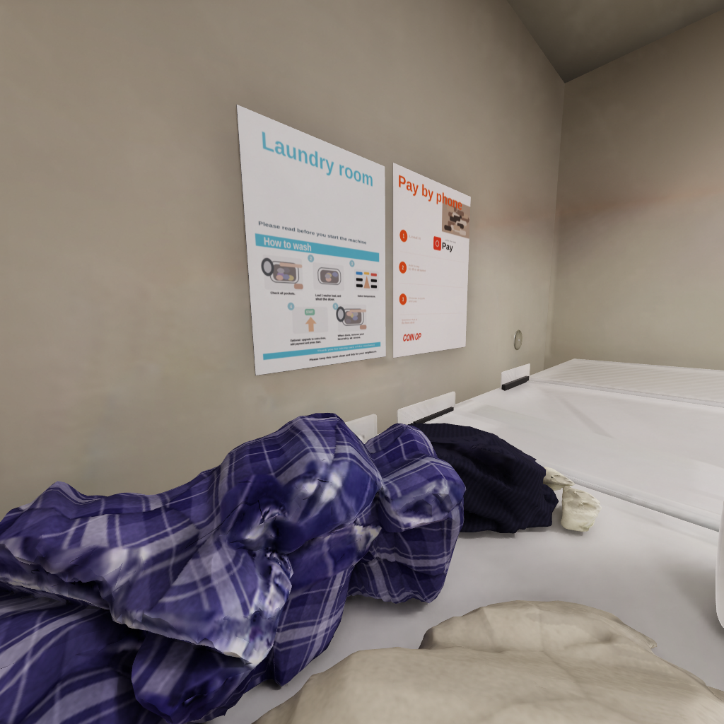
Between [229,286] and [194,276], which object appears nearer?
[194,276]

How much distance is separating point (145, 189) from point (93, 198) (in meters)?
0.077

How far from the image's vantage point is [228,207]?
2.068ft

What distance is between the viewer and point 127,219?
52.7cm

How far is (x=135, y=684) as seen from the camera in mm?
141

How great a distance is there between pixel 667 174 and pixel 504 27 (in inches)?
38.59

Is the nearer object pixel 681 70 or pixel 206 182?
pixel 206 182

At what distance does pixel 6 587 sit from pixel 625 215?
2.225 m

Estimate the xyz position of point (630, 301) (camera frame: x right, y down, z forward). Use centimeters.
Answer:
(135.7, -30.6, 158.1)

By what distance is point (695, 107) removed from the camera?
4.436ft

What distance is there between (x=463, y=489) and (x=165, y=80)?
781 millimetres

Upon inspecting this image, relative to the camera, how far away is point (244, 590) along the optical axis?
16.5 centimetres

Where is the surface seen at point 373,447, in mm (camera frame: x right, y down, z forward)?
(12, 84, 310)

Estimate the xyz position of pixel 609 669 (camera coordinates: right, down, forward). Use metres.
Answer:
(0.126, 0.157, 0.159)

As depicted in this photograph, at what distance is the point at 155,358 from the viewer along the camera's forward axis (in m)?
0.574

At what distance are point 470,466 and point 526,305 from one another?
154.4 centimetres

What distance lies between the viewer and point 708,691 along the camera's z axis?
0.148 m

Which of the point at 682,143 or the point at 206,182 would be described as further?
the point at 682,143

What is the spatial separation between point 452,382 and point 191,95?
110.8cm

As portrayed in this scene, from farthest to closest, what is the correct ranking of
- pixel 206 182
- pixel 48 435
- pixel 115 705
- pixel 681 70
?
pixel 681 70
pixel 206 182
pixel 48 435
pixel 115 705

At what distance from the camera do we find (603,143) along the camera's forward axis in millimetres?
1585

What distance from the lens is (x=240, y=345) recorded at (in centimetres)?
67.4

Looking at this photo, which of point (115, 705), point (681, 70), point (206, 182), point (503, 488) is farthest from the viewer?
point (681, 70)
